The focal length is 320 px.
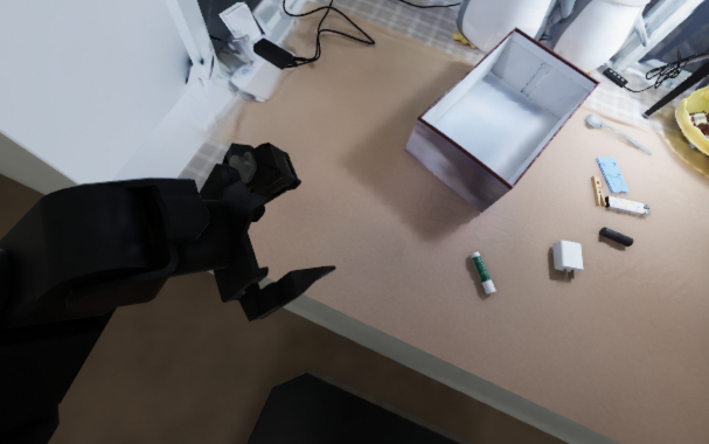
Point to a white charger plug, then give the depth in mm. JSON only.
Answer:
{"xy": [562, 249], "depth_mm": 559}

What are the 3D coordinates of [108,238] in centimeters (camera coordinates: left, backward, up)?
(14.5, -18.6, -1.0)

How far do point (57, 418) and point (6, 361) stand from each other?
0.105 m

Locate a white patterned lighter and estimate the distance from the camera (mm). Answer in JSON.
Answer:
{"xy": [644, 209], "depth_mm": 623}

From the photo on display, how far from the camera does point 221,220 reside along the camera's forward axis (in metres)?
0.240

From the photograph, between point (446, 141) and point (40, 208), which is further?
point (446, 141)

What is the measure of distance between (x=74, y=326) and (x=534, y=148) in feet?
2.461

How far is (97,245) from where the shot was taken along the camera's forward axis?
0.181 m

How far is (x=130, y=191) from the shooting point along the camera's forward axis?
21.3 cm

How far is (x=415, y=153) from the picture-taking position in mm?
610

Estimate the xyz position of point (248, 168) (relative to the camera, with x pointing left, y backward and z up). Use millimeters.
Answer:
(65, -195, 33)

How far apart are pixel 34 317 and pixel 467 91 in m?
0.744

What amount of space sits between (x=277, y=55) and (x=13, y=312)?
55.5 cm

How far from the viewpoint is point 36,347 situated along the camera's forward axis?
214 millimetres

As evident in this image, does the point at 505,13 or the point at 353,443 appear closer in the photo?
the point at 505,13

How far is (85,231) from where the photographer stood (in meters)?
0.182

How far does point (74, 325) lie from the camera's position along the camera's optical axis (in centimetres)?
23.6

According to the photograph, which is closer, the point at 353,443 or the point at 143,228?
the point at 143,228

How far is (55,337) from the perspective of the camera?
0.222 meters
